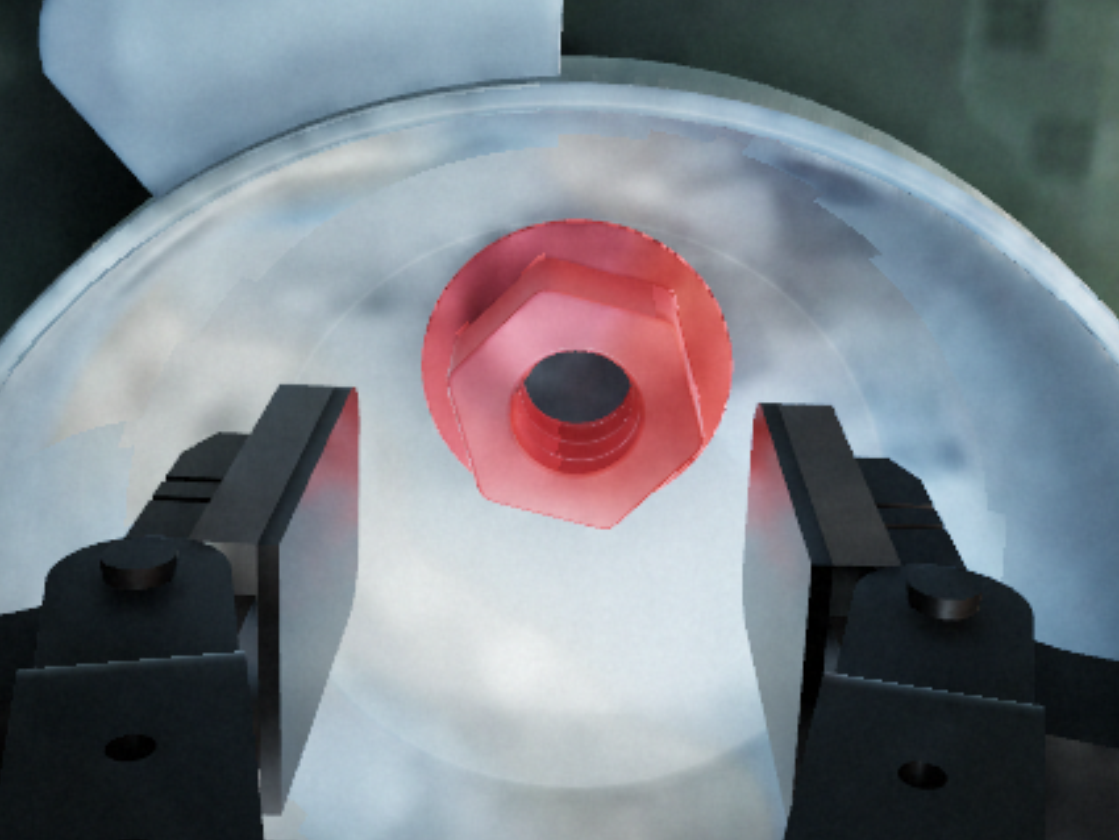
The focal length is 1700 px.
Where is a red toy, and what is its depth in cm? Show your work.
Pixel: (612, 280)
Endpoints: (457, 458), (697, 271)
Apparent size = sqrt((697 - 457)**2 + (458 - 271)**2) = 304 px
Physical size ~ 3.3 cm
Depth = focal length * physical size / apparent size = 1700 * 3.3 / 304 = 18.5 cm
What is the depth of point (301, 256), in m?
0.173
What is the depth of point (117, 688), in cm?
9.0
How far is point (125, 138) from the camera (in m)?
0.128
